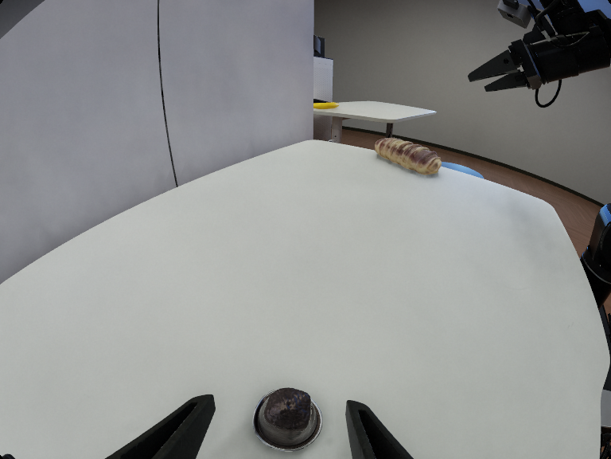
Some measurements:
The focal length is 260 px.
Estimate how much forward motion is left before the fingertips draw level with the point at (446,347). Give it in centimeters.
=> 6.2
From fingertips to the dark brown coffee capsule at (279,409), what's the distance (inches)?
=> 0.3
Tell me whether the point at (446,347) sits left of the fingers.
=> no
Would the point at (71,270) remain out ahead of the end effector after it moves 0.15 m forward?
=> no
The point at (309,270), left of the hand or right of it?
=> right
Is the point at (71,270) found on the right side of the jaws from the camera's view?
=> no
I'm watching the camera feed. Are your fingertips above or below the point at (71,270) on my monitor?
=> below
